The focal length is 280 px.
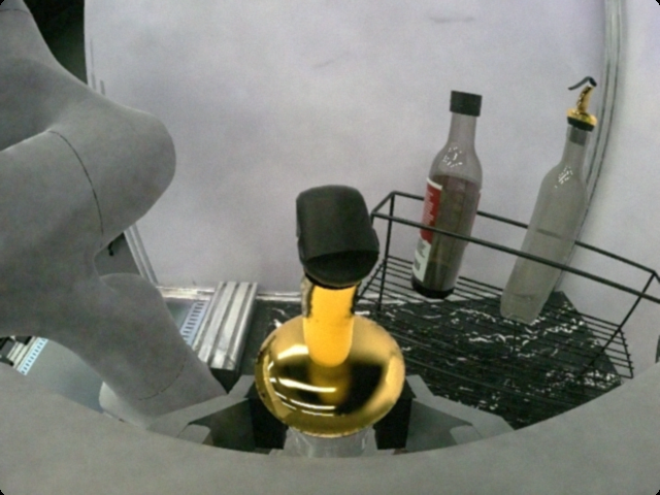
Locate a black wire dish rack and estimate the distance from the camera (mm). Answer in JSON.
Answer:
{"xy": [417, 362], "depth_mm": 238}

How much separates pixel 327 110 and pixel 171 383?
42.2cm

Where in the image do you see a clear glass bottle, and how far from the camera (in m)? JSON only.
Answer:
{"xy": [557, 208], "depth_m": 0.218}

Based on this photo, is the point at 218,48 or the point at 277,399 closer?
the point at 277,399

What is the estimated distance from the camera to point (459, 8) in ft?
0.978

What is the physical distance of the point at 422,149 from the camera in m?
0.435

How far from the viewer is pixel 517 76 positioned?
1.144 ft

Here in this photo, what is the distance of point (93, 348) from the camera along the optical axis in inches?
6.10

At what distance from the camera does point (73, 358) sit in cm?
36.7

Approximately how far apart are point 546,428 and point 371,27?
469mm

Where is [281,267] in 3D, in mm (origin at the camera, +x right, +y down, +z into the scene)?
(-101, 41, 573)

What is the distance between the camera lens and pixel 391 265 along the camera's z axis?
565 mm

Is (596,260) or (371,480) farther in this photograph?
(596,260)

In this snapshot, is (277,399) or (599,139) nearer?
(277,399)

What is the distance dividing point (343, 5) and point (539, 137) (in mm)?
416

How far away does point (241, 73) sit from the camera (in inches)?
14.58

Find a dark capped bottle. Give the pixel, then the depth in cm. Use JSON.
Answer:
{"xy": [455, 179], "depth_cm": 26.0}

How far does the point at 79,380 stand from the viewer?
0.332 metres

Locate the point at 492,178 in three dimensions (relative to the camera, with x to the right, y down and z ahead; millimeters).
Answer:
(303, -128, 456)

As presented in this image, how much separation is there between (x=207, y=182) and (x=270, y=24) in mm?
294
